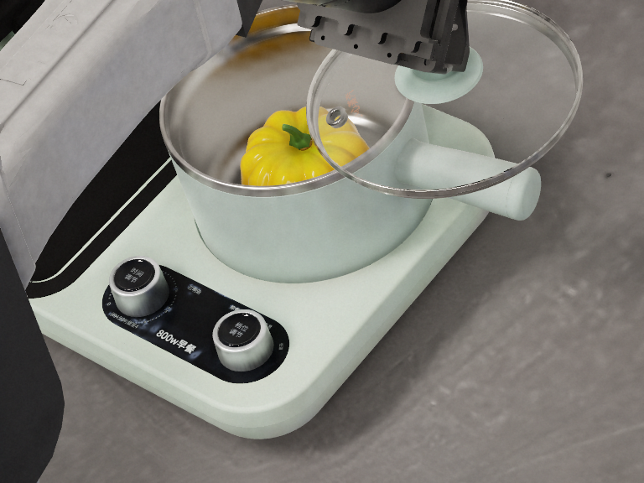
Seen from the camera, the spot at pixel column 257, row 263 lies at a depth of 1.32 metres.
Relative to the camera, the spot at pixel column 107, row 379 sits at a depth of 1.37 metres.
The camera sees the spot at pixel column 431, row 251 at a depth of 1.32 metres.
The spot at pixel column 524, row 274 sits 1.36 metres from the camera.
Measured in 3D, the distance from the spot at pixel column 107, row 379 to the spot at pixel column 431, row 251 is 0.22 metres.
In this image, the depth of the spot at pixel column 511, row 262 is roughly 1.37 metres.
